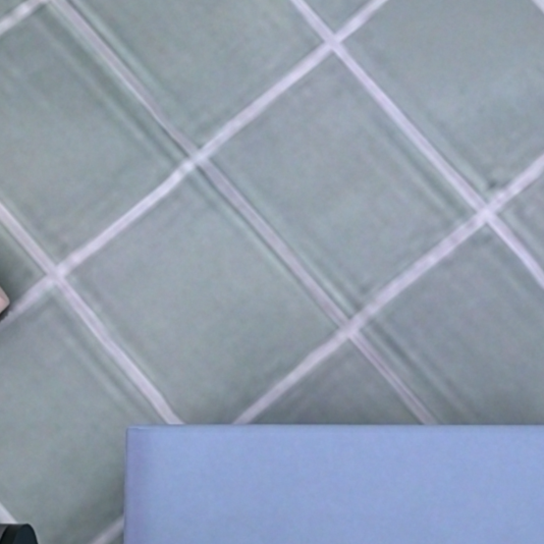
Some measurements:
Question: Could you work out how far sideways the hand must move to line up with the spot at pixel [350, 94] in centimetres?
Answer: Left by 1.1 cm.

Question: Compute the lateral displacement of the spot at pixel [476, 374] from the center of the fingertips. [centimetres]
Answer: Right by 1.5 cm.

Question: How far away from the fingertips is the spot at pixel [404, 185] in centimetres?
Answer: 10.7 cm.

